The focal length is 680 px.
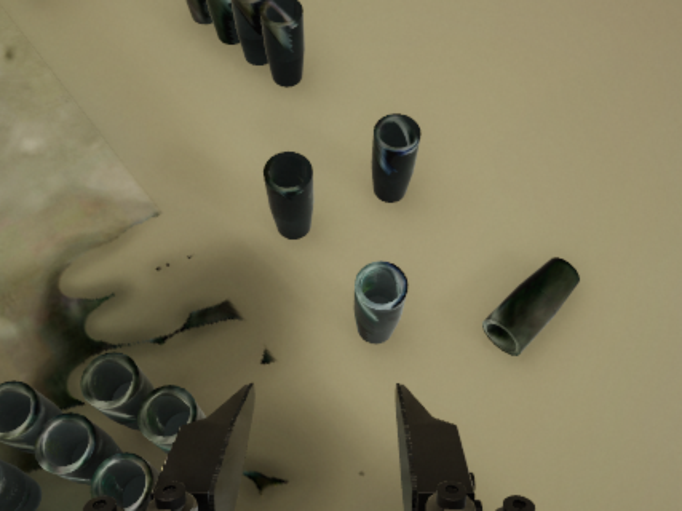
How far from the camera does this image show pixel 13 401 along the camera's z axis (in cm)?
29.3

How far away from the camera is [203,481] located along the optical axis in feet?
0.48

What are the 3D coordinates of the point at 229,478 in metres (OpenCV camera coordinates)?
(-0.026, 0.053, 0.162)

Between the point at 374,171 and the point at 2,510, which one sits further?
the point at 374,171

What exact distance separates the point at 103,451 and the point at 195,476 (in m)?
0.15

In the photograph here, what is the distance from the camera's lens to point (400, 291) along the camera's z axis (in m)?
0.31

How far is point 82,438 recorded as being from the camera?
0.30m

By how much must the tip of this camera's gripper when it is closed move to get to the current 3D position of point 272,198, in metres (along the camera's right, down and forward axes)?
(-0.029, -0.068, 0.131)

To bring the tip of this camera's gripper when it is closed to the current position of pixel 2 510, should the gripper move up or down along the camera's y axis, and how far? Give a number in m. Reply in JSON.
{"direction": "down", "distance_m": 0.062}

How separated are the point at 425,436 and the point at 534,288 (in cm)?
19.0

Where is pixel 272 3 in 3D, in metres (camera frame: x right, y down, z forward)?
(-0.038, -0.140, 0.381)

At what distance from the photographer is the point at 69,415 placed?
275mm

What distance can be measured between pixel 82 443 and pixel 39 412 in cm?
3.2

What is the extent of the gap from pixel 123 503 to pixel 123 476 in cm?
1.4

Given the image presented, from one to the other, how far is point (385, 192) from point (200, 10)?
0.17m

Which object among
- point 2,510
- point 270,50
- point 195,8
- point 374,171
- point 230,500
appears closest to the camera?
point 230,500

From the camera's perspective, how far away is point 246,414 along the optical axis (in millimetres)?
188

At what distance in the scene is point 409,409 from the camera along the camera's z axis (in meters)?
0.18

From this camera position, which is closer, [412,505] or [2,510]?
[412,505]

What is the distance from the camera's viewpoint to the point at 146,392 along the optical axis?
294mm

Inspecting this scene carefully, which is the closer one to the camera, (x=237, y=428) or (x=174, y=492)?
(x=174, y=492)

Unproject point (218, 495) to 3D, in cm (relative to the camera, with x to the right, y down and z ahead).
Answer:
(-2.7, 5.2, 14.9)

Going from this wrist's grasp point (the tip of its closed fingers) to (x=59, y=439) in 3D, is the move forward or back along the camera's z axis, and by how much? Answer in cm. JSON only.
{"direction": "forward", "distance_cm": 8.1}

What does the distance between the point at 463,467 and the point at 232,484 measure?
0.185 ft

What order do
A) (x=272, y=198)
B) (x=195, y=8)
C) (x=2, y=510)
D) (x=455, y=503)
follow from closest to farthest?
(x=455, y=503) → (x=2, y=510) → (x=272, y=198) → (x=195, y=8)

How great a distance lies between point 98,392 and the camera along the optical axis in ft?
0.96

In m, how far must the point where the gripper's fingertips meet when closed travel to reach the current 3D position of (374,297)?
0.13
